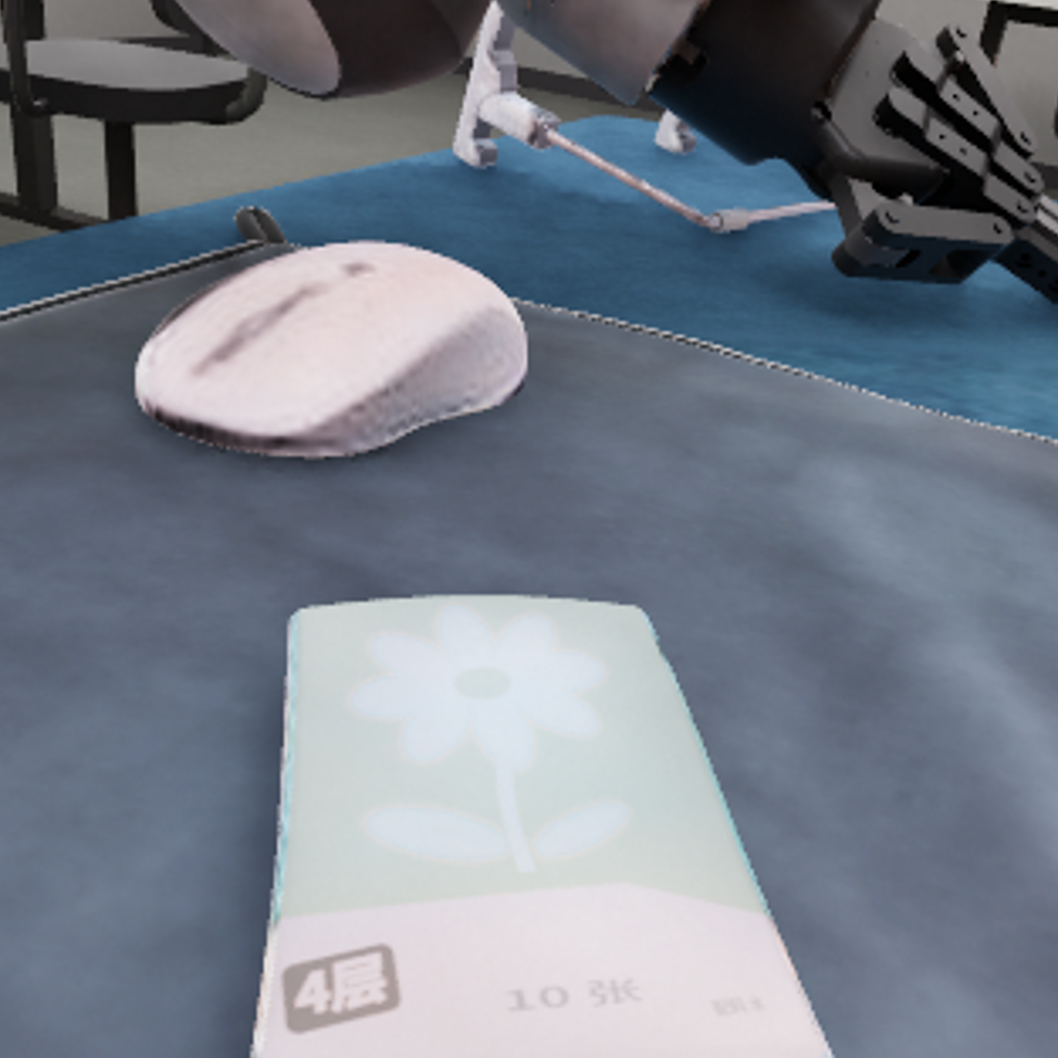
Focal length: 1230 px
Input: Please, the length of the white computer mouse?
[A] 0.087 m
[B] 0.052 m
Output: [A] 0.087 m
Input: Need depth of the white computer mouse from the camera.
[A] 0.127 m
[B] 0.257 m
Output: [B] 0.257 m
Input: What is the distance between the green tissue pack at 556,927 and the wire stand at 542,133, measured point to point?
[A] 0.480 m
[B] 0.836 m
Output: [A] 0.480 m
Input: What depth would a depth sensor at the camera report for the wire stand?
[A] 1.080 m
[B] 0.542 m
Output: [B] 0.542 m
